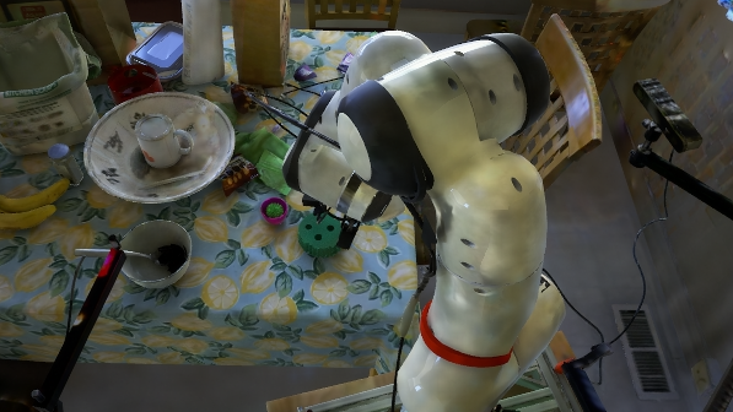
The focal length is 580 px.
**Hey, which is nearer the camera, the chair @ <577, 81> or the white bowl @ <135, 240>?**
Comparing the chair @ <577, 81> with the white bowl @ <135, 240>, the nearer to the camera is the white bowl.

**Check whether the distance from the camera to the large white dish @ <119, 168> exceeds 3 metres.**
no

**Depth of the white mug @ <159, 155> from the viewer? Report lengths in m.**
The white mug @ <159, 155> appears at a camera distance of 1.30 metres.

